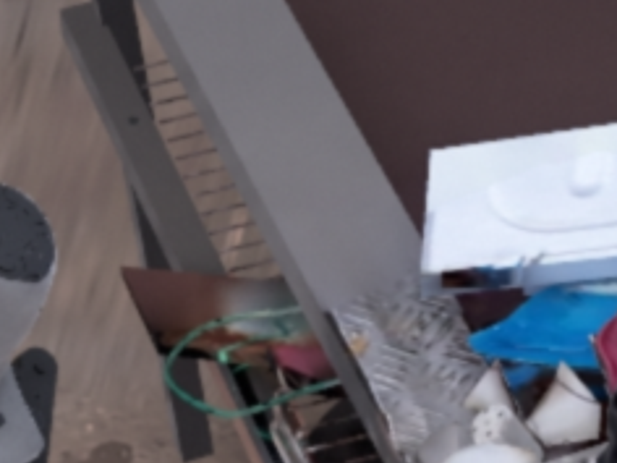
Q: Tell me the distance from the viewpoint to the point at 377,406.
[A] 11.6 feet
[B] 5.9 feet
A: A
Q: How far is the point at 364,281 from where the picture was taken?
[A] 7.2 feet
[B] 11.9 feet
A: B
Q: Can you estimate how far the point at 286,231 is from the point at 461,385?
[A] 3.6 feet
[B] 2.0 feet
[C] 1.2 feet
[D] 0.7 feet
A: D
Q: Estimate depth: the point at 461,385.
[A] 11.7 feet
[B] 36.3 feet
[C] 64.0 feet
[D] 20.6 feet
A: A
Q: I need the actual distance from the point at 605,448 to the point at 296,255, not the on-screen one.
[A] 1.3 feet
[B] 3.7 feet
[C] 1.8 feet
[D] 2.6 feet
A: A
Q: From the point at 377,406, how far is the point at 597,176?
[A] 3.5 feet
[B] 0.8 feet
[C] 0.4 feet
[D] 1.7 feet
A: B
